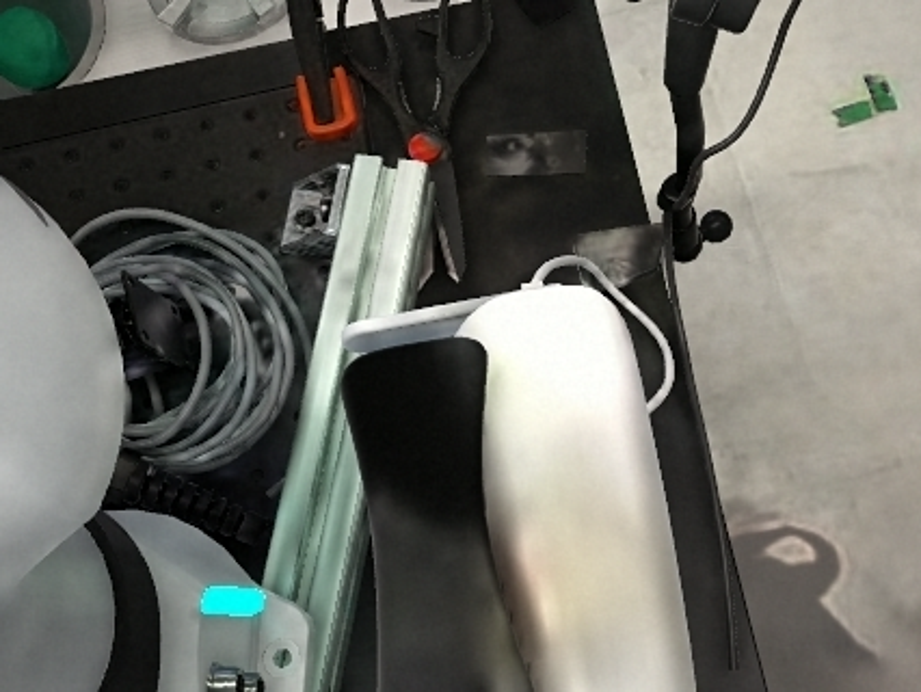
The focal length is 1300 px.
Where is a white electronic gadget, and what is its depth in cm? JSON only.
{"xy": [517, 576], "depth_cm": 47.5}
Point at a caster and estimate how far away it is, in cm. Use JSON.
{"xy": [145, 312], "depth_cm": 64.2}
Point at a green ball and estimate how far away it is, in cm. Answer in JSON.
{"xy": [27, 68], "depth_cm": 106.9}
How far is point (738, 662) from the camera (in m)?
0.629
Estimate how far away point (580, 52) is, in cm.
73.6
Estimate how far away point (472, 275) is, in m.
0.699
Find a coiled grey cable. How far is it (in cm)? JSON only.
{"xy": [249, 431], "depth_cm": 64.9}
